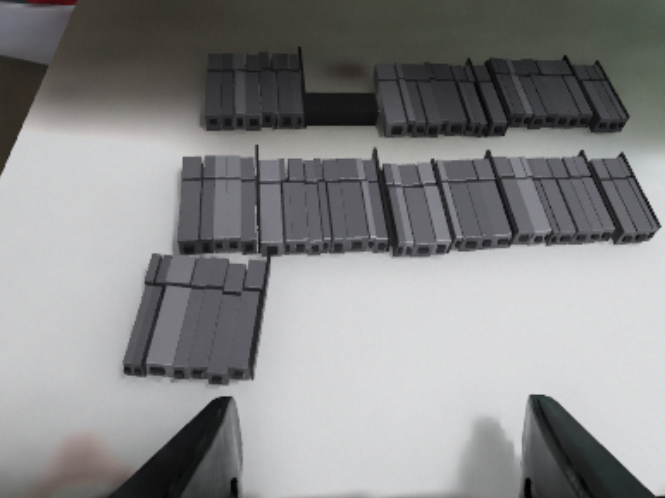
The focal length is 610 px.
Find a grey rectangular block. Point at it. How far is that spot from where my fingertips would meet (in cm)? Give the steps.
Where the fingertips would meet: at (377, 431), depth ≈ 10.0 cm
Grey rectangular block: at (166, 357), depth ≈ 10.7 cm
Forward = object depth - fingertip depth = 10.7 - 10.0 = 0.7 cm
Right of the fingertips ≈ -3.7 cm
Down from the fingertips ≈ -1.0 cm
Straight-line distance = sqrt(forward^2 + right^2 + down^2) = sqrt(0.7^2 + (-3.7)^2 + (-1.0)^2) = 3.9 cm
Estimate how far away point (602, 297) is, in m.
0.137
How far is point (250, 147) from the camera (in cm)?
14.9
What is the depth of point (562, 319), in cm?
13.2
